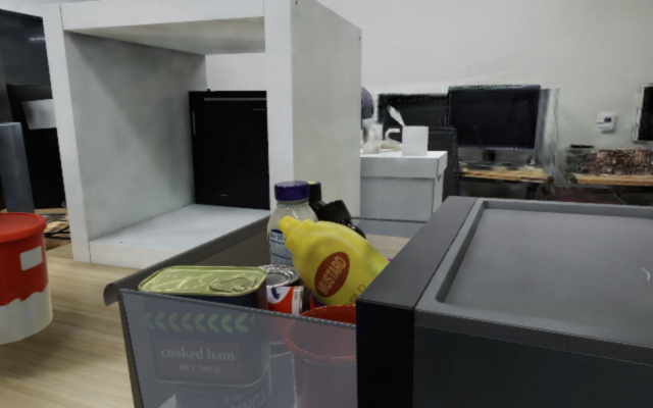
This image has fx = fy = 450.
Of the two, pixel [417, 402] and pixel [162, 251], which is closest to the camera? Pixel [417, 402].
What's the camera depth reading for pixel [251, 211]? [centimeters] 96.8 cm.
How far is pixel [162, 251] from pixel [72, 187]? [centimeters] 19.0 cm.
